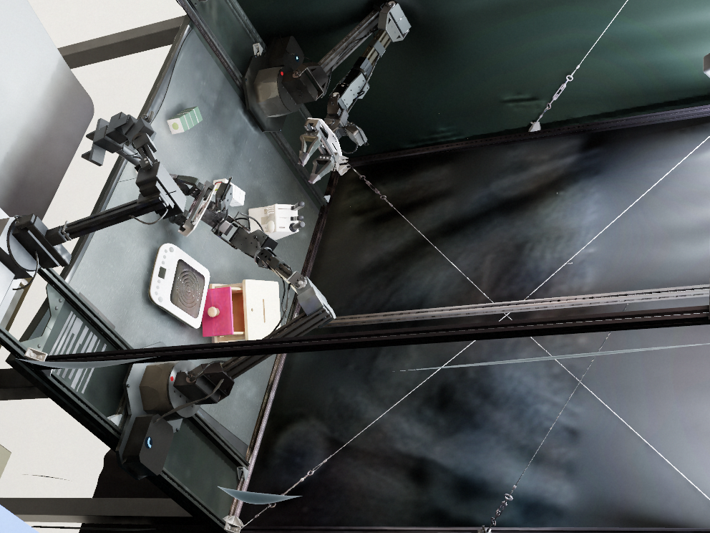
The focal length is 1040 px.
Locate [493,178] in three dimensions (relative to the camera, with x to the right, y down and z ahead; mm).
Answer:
(385, -246, 2901)

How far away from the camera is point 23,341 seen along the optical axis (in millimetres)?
2014

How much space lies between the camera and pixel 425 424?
8.162 ft

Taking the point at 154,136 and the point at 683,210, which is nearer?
the point at 154,136

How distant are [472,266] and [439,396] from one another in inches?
15.51

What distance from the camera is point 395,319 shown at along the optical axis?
8.920 feet

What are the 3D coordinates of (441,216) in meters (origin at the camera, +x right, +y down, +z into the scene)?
(0.240, -0.138, 2.897)

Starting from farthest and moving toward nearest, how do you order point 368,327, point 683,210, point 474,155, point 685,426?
point 474,155
point 368,327
point 683,210
point 685,426

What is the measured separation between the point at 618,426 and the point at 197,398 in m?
0.914

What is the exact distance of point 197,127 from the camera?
101.91 inches

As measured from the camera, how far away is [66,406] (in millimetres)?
2112

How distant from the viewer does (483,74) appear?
9.173 ft

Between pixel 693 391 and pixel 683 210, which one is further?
pixel 683 210

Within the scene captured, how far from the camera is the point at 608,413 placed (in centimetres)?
229.5

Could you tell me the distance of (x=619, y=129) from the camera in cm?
280.6

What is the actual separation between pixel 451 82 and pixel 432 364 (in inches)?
31.17

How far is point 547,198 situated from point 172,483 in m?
1.215

